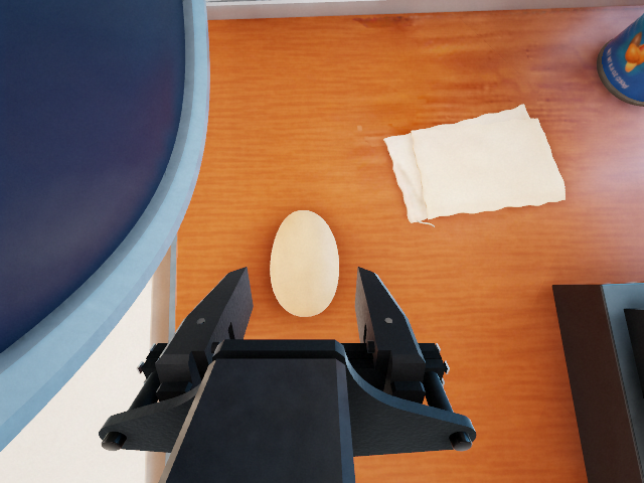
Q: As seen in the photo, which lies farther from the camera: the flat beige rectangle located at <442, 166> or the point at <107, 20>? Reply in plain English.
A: Looking at the flat beige rectangle located at <442, 166> and the point at <107, 20>, the one further back is the flat beige rectangle located at <442, 166>.
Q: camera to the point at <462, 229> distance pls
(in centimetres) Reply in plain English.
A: The depth of the point at <462, 229> is 19.2 cm.
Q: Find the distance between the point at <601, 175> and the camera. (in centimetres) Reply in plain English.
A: The point at <601, 175> lies at roughly 20.1 cm from the camera.
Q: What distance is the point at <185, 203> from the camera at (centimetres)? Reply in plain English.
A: The z-distance from the camera to the point at <185, 203> is 8.9 cm.
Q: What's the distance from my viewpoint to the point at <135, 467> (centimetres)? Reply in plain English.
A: Relative to the camera, the point at <135, 467> sits at a depth of 17.2 cm.
